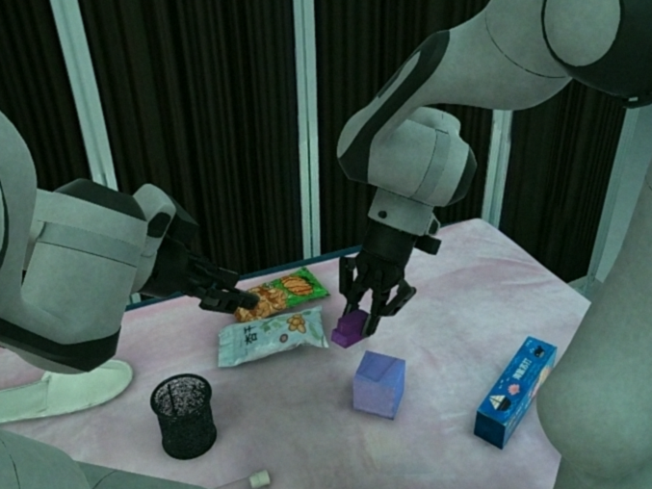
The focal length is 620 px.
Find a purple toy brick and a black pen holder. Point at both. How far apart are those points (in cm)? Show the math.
Purple toy brick: at (349, 335), depth ≈ 91.9 cm
Black pen holder: at (186, 446), depth ≈ 92.3 cm
Offset across the image ≈ 29.5 cm
Depth offset = 92.3 − 91.9 = 0.4 cm
Straight-line distance = √(offset across the image² + depth offset²) = √(29.5² + 0.4²) = 29.5 cm
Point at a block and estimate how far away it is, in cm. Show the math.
Position in the image: (383, 385)
Edges: (371, 414), (386, 355)
Size in the image = √((386 − 371)² + (414 − 355)²) = 61 px
Physical size ≈ 9.8 cm
Distance = focal length × physical size ÷ size in the image = 620 × 9.8 ÷ 61 = 99.6 cm
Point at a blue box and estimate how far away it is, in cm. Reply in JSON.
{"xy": [518, 384], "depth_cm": 97.0}
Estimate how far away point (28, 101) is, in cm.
130.5
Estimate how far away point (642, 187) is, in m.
0.49
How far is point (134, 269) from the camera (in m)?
0.60
